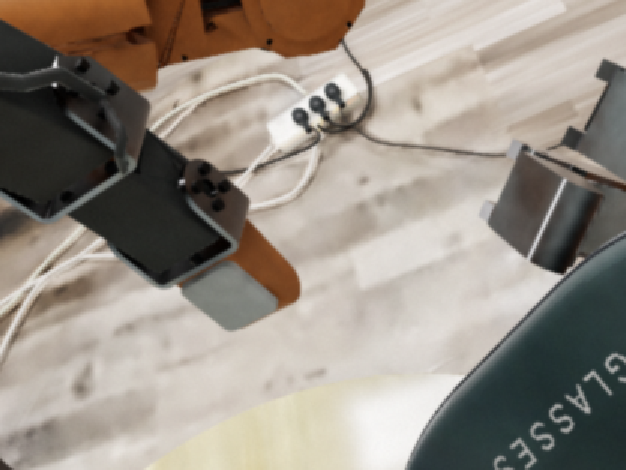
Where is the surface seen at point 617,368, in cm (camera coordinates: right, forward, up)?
(8.4, 24.7, -3.7)

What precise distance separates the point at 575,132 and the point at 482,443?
0.342 feet

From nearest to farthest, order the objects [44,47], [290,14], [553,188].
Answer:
[44,47] → [553,188] → [290,14]

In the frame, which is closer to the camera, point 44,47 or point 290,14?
point 44,47

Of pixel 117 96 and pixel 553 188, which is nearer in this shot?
pixel 117 96

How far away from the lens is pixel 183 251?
0.277 metres

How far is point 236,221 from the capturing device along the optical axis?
0.275 metres

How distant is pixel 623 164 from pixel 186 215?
130 millimetres

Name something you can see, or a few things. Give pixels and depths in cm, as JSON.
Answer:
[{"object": "white power strip", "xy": [303, 113], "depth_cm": 180.4}, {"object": "white electrical cable", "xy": [95, 256], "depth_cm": 189.6}]

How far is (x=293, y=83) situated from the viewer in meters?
1.925

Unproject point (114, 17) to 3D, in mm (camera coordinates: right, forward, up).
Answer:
(-88, 403, 97)

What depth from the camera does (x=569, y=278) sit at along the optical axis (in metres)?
0.272

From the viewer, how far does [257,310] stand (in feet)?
0.941

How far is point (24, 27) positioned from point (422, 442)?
0.792ft

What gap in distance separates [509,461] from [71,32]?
26.0 centimetres

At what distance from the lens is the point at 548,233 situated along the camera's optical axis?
0.921ft

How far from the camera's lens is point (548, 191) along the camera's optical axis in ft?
0.931

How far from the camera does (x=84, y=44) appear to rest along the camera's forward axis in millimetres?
401
